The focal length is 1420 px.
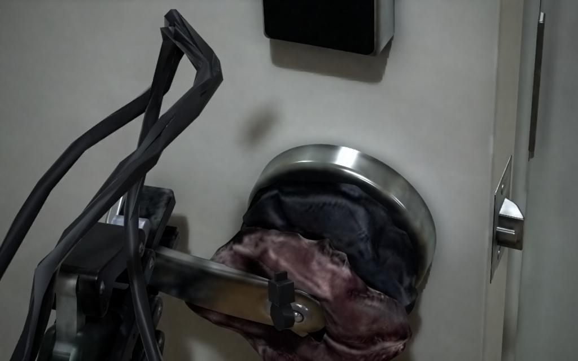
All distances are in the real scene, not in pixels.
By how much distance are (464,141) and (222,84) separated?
0.377 ft

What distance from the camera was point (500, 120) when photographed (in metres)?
0.616

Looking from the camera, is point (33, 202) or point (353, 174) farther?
point (353, 174)

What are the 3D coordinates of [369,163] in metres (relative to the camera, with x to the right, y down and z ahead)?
(0.036, -0.008, 0.638)

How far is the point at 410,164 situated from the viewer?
0.636 metres

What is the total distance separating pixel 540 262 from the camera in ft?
2.745

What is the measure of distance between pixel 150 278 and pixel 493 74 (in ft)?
0.617

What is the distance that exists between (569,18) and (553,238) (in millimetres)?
153

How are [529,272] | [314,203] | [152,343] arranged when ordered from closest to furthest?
[152,343] → [314,203] → [529,272]

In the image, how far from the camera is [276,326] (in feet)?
1.431

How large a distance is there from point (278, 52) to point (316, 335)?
14.0cm

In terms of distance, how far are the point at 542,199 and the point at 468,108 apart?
21.8cm

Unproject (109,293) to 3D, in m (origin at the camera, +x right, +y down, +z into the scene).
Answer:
(-0.074, 0.047, 0.585)

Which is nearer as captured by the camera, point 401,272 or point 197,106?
point 197,106

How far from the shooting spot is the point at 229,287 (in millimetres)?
636

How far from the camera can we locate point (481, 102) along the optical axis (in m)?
0.598

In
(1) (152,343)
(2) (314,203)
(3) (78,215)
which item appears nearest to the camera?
(1) (152,343)

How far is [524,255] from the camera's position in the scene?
83.6cm

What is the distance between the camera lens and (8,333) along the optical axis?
0.841 meters

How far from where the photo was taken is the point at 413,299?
2.070 feet

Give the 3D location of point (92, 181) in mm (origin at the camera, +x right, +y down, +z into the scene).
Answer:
(-101, 0, 724)

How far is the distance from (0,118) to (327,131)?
18.2 cm

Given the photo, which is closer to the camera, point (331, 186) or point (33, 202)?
point (33, 202)
